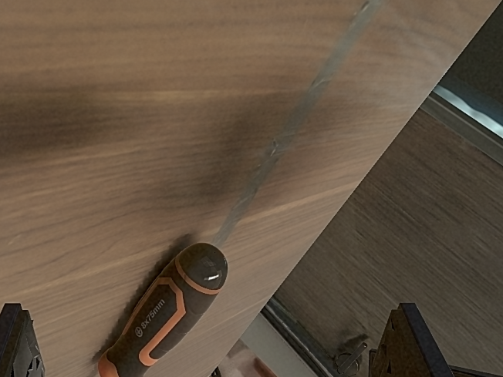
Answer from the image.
- is it lined up with point 261,66 within 0.7 inches or not
Return a boolean.
- false
- Question for the scene: gripper goes 5 inches ahead in its facing direction — is point 21,256 still beyond it? Return a boolean.
- false
- Say whether the arm needs to shift left or right to align with point 21,256. Tell me briefly.
- Left, as far as I can tell.
